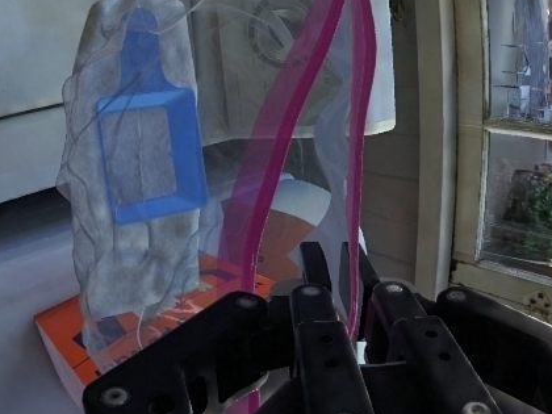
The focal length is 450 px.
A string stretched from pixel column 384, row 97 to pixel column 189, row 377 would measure 481 mm.
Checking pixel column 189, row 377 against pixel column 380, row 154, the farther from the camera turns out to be pixel column 380, row 154.
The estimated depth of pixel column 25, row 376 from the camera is 450 mm.
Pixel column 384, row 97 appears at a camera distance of 521 mm.
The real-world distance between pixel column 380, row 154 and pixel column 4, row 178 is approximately 606 mm.
